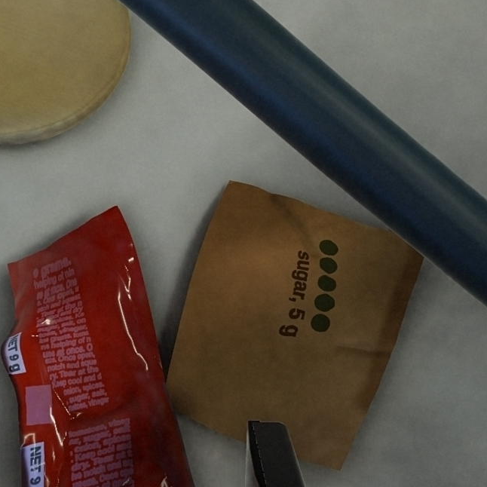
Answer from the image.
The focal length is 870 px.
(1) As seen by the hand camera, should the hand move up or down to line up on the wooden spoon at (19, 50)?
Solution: up
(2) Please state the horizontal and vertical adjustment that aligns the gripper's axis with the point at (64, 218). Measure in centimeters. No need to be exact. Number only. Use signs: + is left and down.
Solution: +1, -3
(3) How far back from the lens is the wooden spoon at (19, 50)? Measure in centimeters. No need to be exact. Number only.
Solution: 22
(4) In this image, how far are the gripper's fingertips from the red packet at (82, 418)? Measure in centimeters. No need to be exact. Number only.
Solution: 2
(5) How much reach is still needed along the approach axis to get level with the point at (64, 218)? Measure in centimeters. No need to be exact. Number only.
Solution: 6
